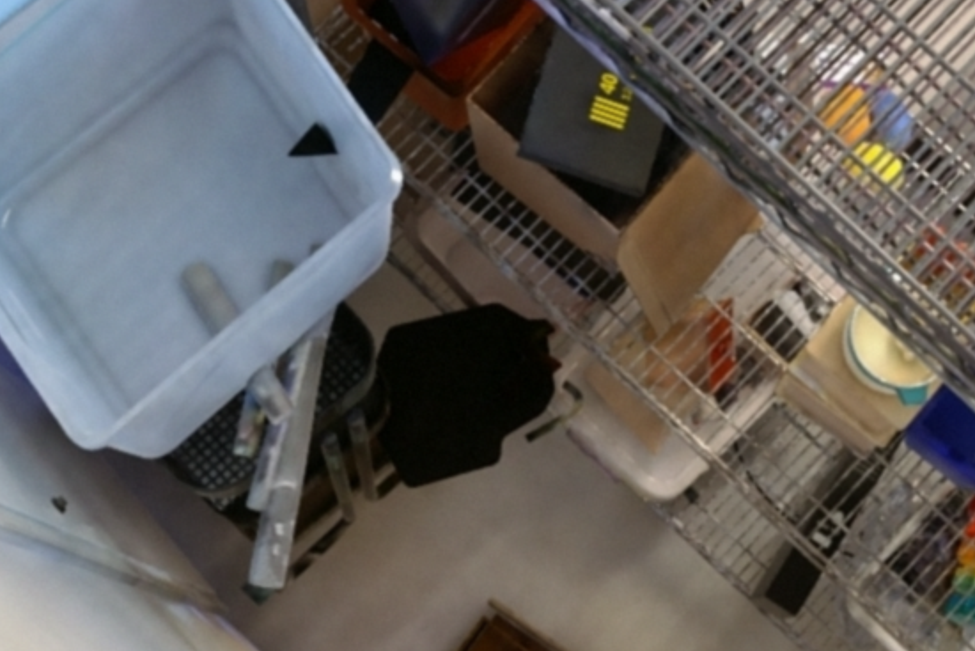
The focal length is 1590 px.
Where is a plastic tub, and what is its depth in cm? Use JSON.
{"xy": [85, 227], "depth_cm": 190.8}
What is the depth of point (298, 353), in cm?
192.7
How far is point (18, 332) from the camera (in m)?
1.661
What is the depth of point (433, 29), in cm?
183.8
